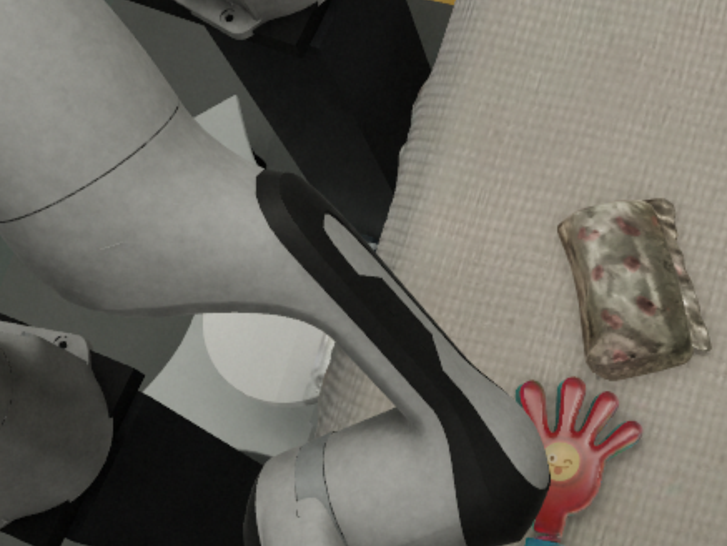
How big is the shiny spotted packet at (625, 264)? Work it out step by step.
Actual size: about 14.9 cm
Edges: (610, 201), (653, 372)
Size in pixels = sqrt((653 - 610)^2 + (372 - 201)^2) = 176 px
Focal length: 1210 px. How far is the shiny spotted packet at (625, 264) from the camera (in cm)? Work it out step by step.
Depth = focal length * actual size / size in pixels = 1210 * 14.9 / 176 = 102.4 cm
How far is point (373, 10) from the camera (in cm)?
122.3
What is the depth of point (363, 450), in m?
0.691
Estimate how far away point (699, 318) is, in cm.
101.6
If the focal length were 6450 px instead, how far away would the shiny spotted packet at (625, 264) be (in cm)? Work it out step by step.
Depth = focal length * actual size / size in pixels = 6450 * 14.9 / 176 = 546.1 cm
